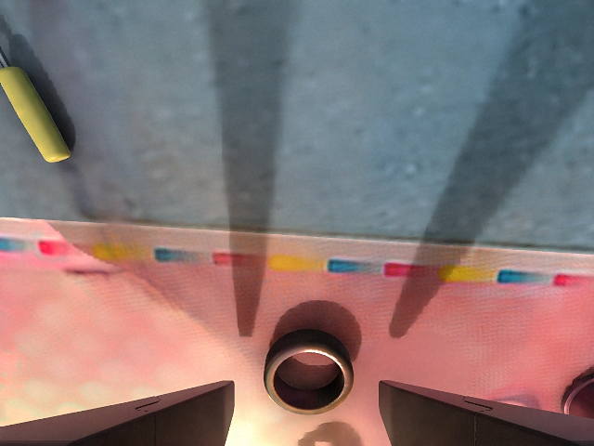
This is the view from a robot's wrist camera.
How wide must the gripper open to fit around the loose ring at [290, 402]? 1.3 inches
